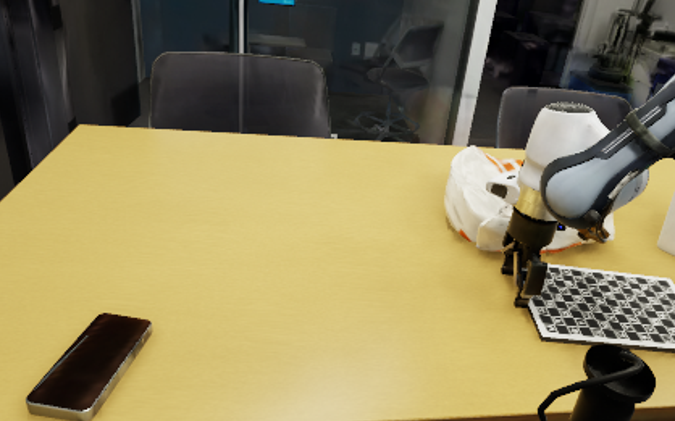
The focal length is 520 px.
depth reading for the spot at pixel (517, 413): 68.3 cm
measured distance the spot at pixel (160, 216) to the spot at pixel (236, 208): 14.0 cm
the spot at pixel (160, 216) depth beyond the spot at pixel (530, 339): 23.6 cm
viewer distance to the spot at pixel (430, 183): 125.5 cm
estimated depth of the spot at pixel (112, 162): 122.3 cm
